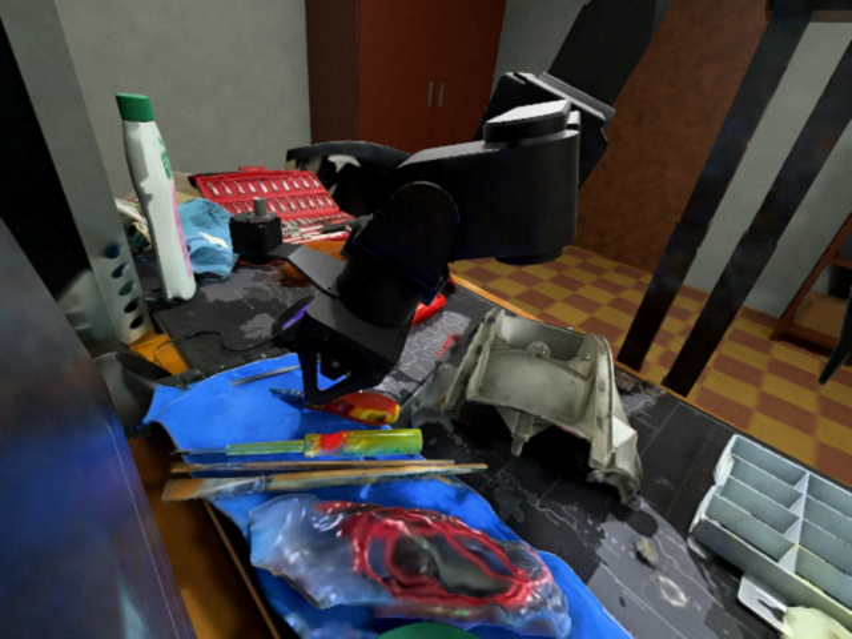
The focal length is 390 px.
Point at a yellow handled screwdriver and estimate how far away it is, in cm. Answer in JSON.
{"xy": [398, 438], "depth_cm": 30.1}
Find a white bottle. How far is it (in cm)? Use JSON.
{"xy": [171, 280], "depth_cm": 49.0}
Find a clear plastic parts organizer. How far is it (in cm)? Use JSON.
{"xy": [784, 538], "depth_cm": 28.5}
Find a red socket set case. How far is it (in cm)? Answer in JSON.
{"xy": [301, 195], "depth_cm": 81.4}
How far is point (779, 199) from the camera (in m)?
0.57
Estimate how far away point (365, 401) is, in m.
0.32
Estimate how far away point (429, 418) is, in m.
0.35
